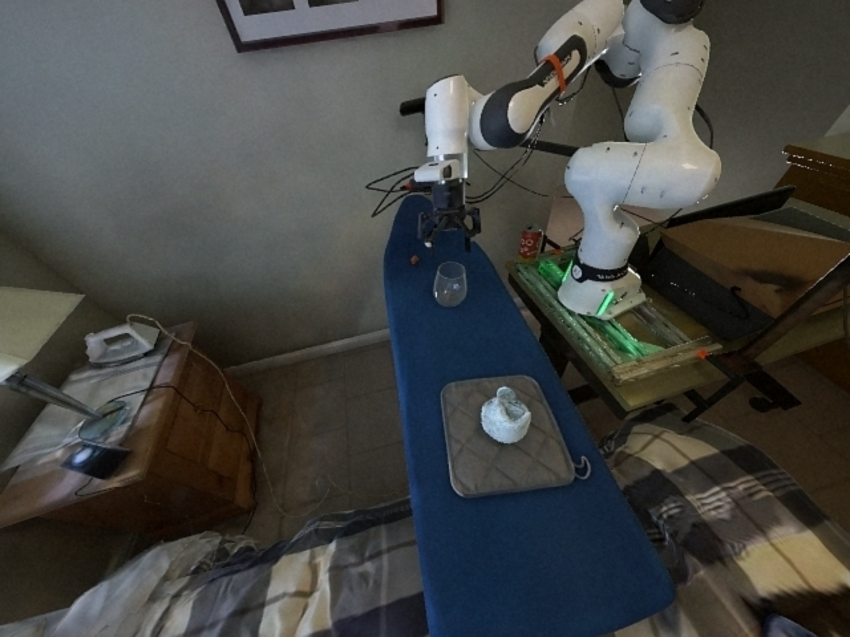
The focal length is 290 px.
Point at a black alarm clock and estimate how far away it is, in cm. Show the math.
Pixel: (81, 458)
Endpoints: (91, 477), (100, 441)
Size in the image = sqrt((100 - 91)^2 + (477 - 441)^2) = 37 px
Actual size: about 9.7 cm
Depth = focal length * actual size / size in the image = 290 * 9.7 / 37 = 76.0 cm
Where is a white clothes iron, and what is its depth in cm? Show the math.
Pixel: (138, 351)
Endpoints: (119, 325), (129, 363)
Size in the image = sqrt((129 - 119)^2 + (363 - 325)^2) = 39 px
Actual size: about 15.0 cm
Depth = focal length * actual size / size in the image = 290 * 15.0 / 39 = 111.5 cm
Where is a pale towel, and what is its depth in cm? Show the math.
Pixel: (508, 422)
Endpoints: (488, 435), (521, 402)
Size in the image = sqrt((521 - 488)^2 + (435 - 402)^2) = 47 px
Actual size: about 8.1 cm
Depth = focal length * actual size / size in the image = 290 * 8.1 / 47 = 50.0 cm
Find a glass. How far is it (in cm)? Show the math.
Pixel: (456, 280)
Endpoints: (450, 261), (450, 306)
Size in the image = 306 - 261 = 45 px
Actual size: about 11.9 cm
Depth = focal length * actual size / size in the image = 290 * 11.9 / 45 = 76.7 cm
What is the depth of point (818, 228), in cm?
75.7
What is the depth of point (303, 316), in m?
1.62
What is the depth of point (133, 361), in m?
1.09
